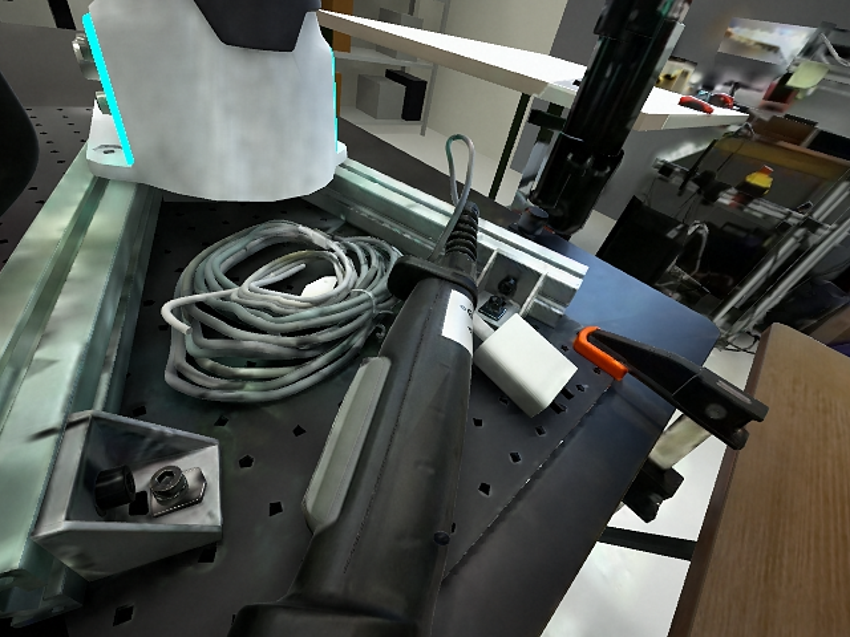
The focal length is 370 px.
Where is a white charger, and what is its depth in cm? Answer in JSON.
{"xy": [518, 362], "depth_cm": 20.1}
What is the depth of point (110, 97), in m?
0.21
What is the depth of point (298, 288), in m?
0.25
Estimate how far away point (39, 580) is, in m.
0.10
